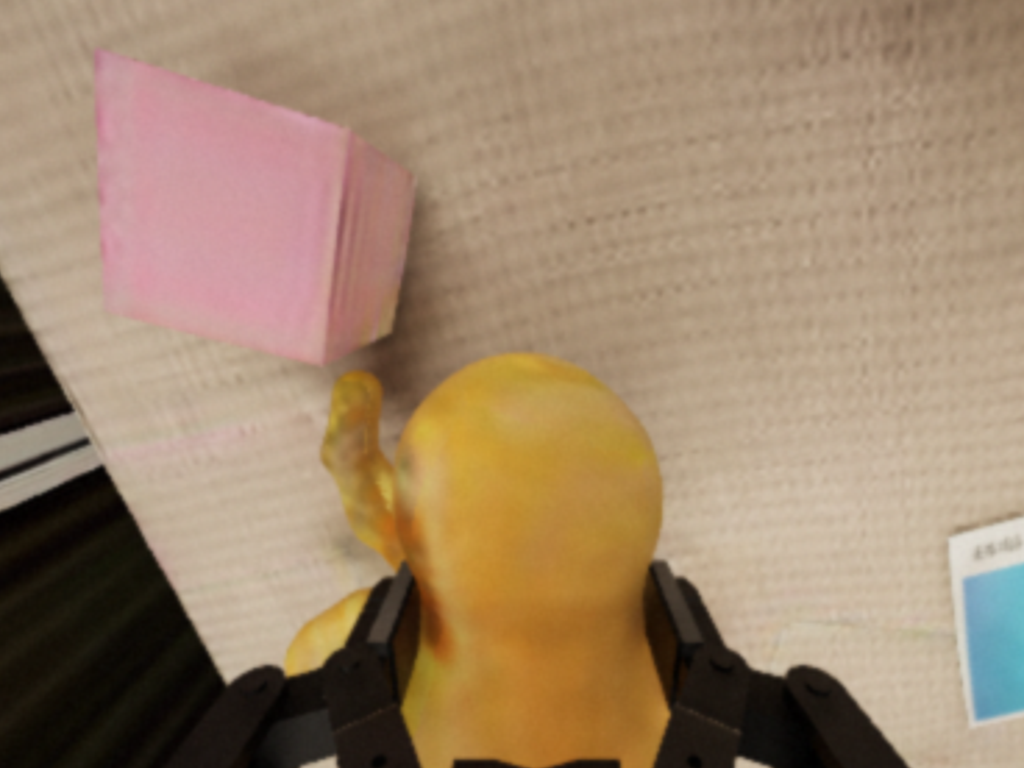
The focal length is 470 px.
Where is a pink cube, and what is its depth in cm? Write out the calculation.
Pixel: (201, 224)
Edges: (205, 336), (265, 103)
Span in the image = sqrt((265 - 205)^2 + (336 - 103)^2) = 241 px
Physical span ≈ 7.0 cm
Distance from the camera = focal length * physical span / span in the image = 470 * 7.0 / 241 = 13.7 cm
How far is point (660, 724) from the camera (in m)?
0.14
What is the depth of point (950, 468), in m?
0.23
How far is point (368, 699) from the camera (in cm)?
9.7
